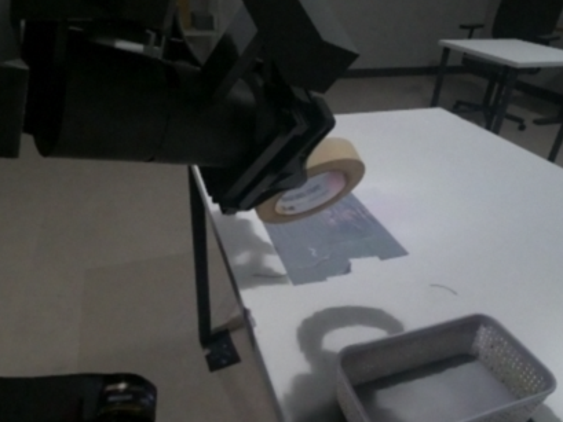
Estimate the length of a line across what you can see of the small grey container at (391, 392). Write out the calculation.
Actual size ≈ 19.1 cm
Edges: (344, 415), (543, 364)
Apparent size = √((543 − 344)² + (415 − 364)²) = 205 px
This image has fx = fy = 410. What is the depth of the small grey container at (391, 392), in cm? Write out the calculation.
Depth = focal length × actual size / apparent size = 410 × 19.1 / 205 = 38.2 cm
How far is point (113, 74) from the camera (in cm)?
18.5
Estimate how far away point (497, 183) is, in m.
0.824
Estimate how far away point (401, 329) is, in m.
0.482
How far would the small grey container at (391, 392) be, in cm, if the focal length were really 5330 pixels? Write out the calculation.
Depth = focal length × actual size / apparent size = 5330 × 19.1 / 205 = 496.6 cm
